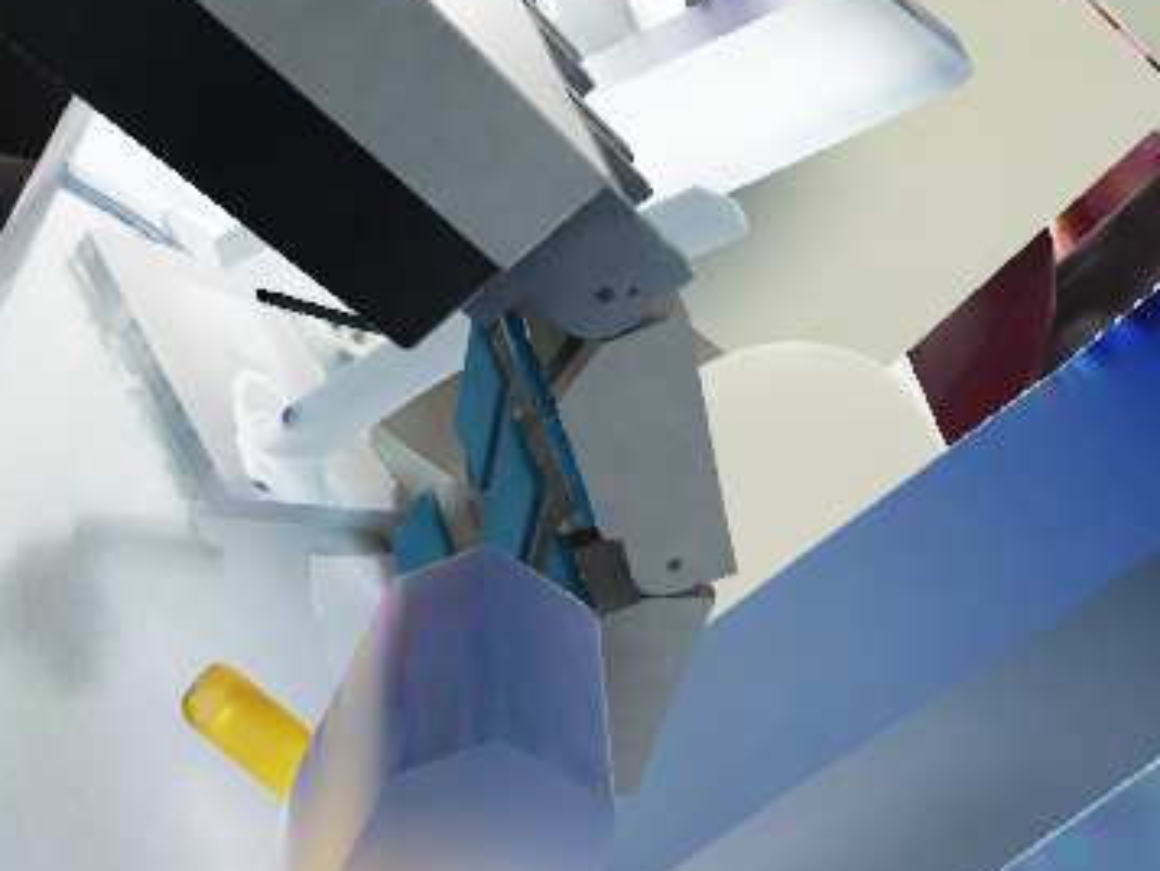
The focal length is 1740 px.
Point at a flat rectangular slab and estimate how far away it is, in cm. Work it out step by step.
Pixel: (242, 346)
Opposite edges: (220, 516), (273, 292)
Size in pixels = √((273 − 220)² + (516 − 292)²) = 230 px
Actual size ≈ 6.0 cm
Depth = focal length × actual size / size in pixels = 1740 × 6.0 / 230 = 45.4 cm
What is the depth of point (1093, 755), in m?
0.372
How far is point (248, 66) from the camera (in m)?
0.210
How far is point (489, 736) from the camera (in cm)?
28.2
